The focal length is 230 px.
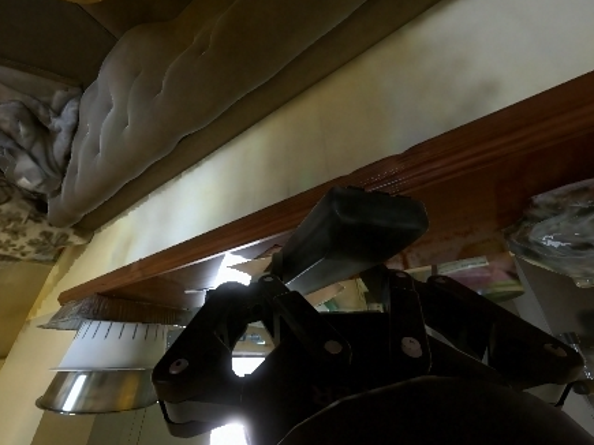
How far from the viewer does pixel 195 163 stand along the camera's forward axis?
2.246 ft

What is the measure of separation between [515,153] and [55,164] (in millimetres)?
1169

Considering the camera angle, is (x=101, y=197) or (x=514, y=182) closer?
(x=514, y=182)

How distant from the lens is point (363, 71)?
1.466 ft

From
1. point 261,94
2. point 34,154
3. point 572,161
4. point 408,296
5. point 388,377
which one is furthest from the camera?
point 34,154

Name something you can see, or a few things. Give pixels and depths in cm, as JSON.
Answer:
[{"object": "tray", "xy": [129, 311], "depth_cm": 54.2}, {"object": "metal bowl", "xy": [115, 393], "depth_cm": 46.1}, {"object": "grey cloth", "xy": [23, 130], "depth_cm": 73.1}, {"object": "white colander", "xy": [107, 346], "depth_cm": 49.7}, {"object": "black rectangular box", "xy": [342, 251], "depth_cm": 11.3}]

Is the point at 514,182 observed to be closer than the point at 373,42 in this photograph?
Yes

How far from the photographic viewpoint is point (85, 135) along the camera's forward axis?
2.498 ft

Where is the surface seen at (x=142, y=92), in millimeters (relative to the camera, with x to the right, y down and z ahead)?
(-387, -321, 579)

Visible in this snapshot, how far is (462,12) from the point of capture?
0.378 m

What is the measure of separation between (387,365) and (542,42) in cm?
41.6

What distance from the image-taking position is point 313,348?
7.1 cm

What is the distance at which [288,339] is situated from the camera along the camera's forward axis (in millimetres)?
83

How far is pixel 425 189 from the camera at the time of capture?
22.4 centimetres

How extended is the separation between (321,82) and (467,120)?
32.1cm

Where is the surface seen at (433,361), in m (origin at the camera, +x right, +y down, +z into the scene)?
(0.044, 0.046, 0.073)

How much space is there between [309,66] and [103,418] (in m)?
1.488

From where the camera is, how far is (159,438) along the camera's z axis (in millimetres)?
1023
